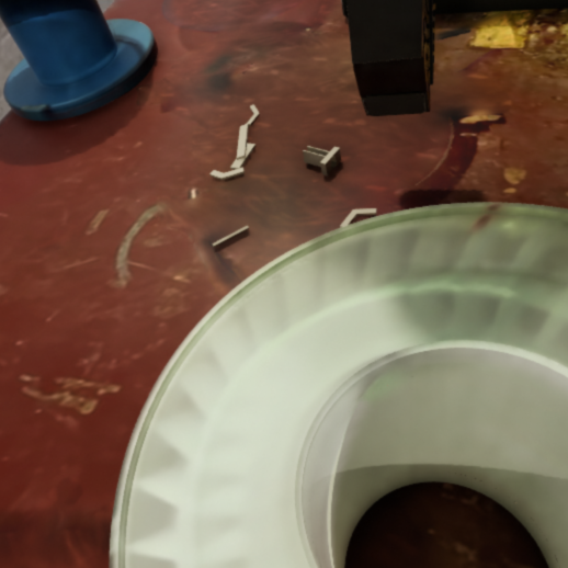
Question: Checking: how far is the surface at (x=9, y=374) from my camera right now, in cm? Answer in JSON.
Answer: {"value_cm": 25.5}

Question: Between the surface at (x=509, y=481) and the blue plastic spool @ (x=101, y=65), which is at greater depth? Answer in JSON.
Answer: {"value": "blue plastic spool @ (x=101, y=65)"}

Question: the camera and the surface at (x=129, y=137) less than 90cm apart? Answer in JSON.
Answer: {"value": true}

Question: From this vantage point, how far off is the surface at (x=472, y=108), in cm? Answer in JSON.
Answer: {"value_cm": 30.9}

Question: How far is the surface at (x=67, y=257) away from the blue plastic spool @ (x=101, y=65), in cm? Answer in JSON.
Answer: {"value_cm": 19.2}

Question: Which lies at a shorter distance from the camera: the surface at (x=413, y=458) or the surface at (x=67, y=257)? Answer in JSON.
Answer: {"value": "surface at (x=413, y=458)"}

